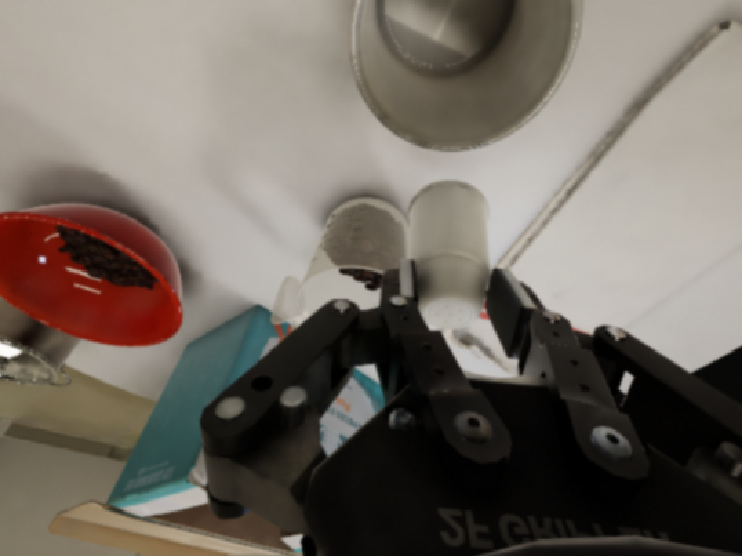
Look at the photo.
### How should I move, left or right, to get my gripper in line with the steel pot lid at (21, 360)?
left

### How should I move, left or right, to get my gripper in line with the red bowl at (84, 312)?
left

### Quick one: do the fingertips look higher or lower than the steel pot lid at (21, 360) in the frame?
higher

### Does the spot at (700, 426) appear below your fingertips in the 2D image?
yes

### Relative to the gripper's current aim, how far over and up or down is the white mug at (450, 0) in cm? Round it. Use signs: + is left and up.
(+0, +13)

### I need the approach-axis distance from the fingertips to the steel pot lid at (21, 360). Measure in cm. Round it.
13

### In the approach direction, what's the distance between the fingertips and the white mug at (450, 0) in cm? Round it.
8

